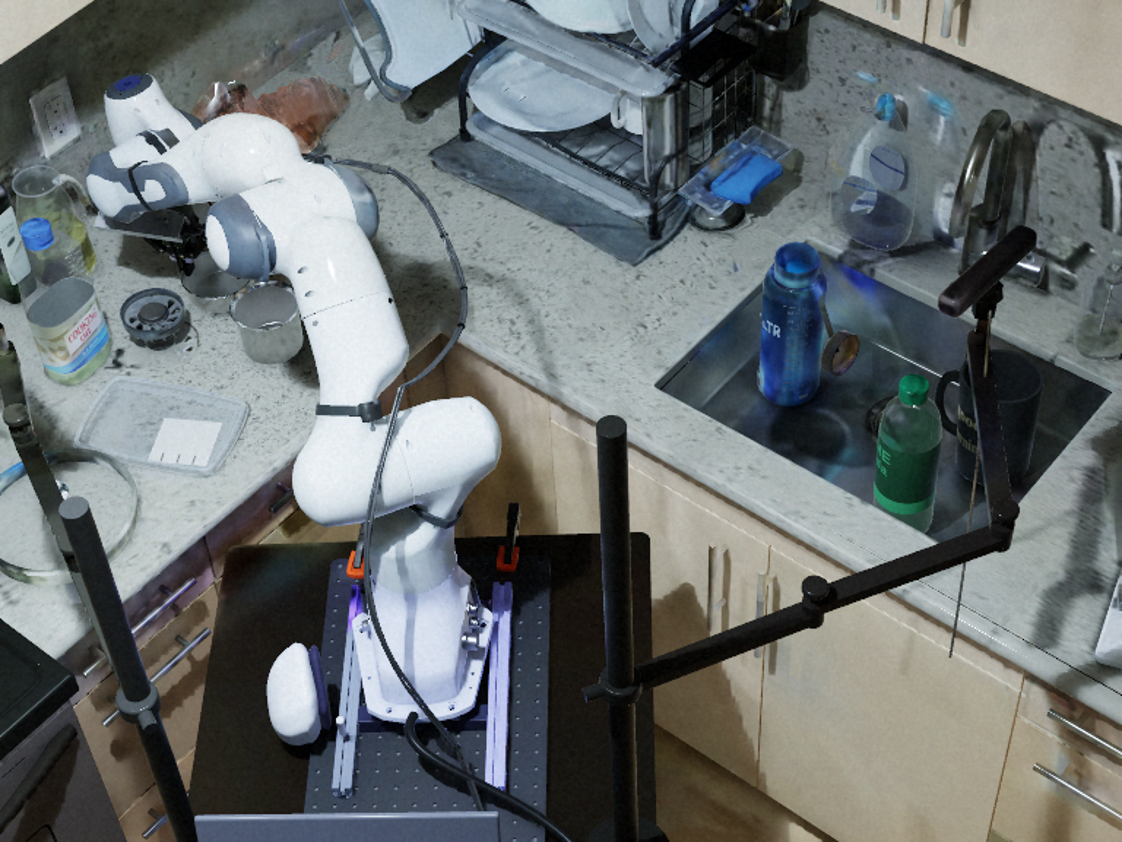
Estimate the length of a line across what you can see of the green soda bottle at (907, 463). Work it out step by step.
Physical size ≈ 8.3 cm
Edge pixels: (876, 461), (937, 466)
Size in pixels = √((937 - 876)² + (466 - 461)²) = 61 px
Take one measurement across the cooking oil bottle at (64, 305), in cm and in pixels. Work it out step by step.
Physical size ≈ 10.5 cm
Edge pixels: (26, 319), (96, 295)
Size in pixels = √((96 - 26)² + (319 - 295)²) = 74 px
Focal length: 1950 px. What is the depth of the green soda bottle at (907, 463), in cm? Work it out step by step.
Distance from the camera = focal length × physical size / size in pixels = 1950 × 8.3 / 61 = 265.3 cm
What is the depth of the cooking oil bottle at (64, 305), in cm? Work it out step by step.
Distance from the camera = focal length × physical size / size in pixels = 1950 × 10.5 / 74 = 276.7 cm
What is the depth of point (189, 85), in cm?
319.1
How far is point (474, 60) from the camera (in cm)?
312.5
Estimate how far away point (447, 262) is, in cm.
301.8
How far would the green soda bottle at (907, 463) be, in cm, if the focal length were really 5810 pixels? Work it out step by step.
Distance from the camera = focal length × physical size / size in pixels = 5810 × 8.3 / 61 = 790.5 cm
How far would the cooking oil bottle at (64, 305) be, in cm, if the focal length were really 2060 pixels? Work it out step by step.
Distance from the camera = focal length × physical size / size in pixels = 2060 × 10.5 / 74 = 292.3 cm
